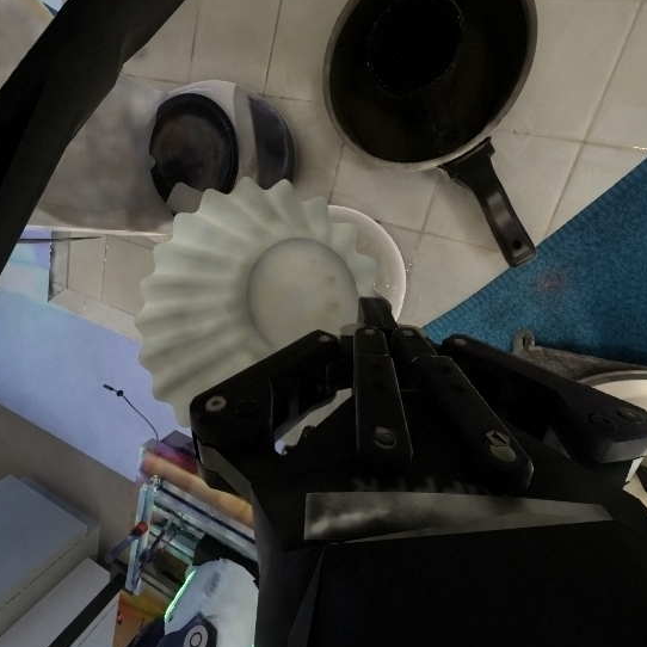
greater camera distance (the black measuring cup seen at 419,48, the surface at 233,225) = black measuring cup seen at 419,48
depth reading for the surface at 513,239 (meters) = 0.269
greater camera distance (the surface at 620,315, the surface at 142,171) = surface at 142,171
nearest to cam (the surface at 491,1|the surface at 479,429) = surface at 479,429
direct distance the surface at 142,171–the surface at 513,239 (meters) = 0.404
the surface at 586,171 camera depth (meters) = 0.285
